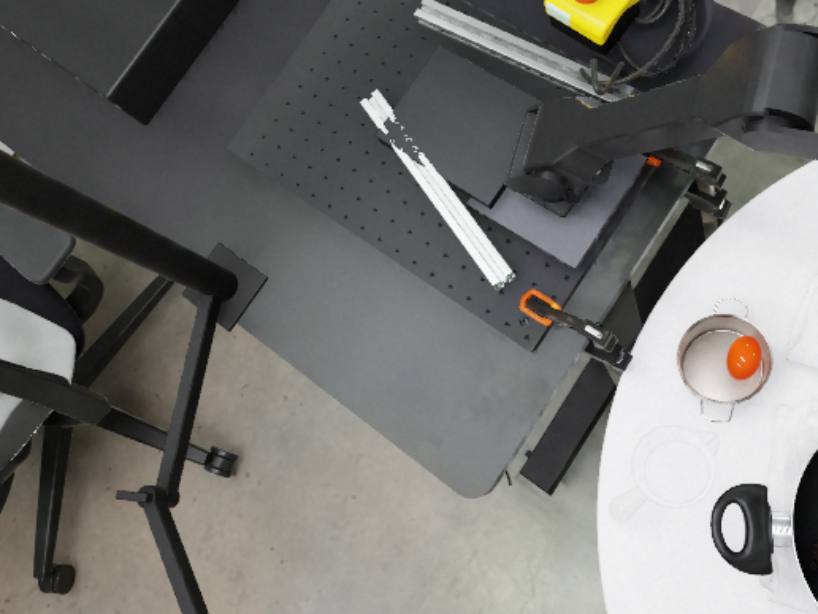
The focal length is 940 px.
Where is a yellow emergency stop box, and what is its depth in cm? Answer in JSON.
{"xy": [598, 29], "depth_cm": 100.3}
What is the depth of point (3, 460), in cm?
147.8
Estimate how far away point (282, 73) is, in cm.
114.1
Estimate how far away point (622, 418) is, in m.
1.037
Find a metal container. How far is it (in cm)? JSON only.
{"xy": [703, 337], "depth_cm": 103.8}
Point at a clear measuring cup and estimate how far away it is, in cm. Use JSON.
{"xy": [677, 476], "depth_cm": 100.2}
